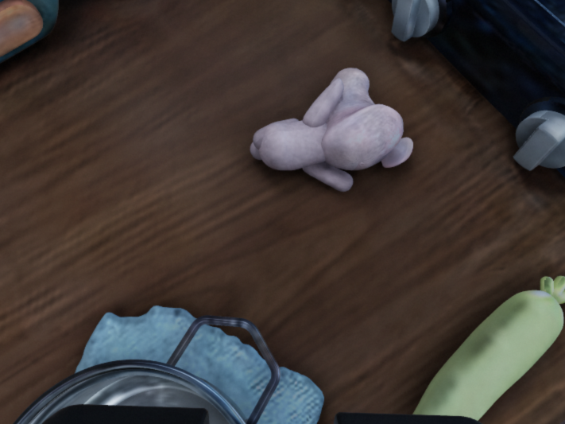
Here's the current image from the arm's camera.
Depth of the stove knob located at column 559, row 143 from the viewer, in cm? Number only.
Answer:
16.8
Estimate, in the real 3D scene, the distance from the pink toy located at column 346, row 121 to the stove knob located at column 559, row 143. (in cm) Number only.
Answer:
9.6
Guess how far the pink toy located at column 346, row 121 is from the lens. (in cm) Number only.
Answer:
16.8
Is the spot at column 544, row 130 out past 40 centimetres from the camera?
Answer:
No.
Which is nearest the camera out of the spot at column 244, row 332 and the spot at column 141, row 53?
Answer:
spot at column 244, row 332
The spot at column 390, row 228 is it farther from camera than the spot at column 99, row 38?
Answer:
No.
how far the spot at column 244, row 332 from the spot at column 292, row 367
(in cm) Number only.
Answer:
2.6
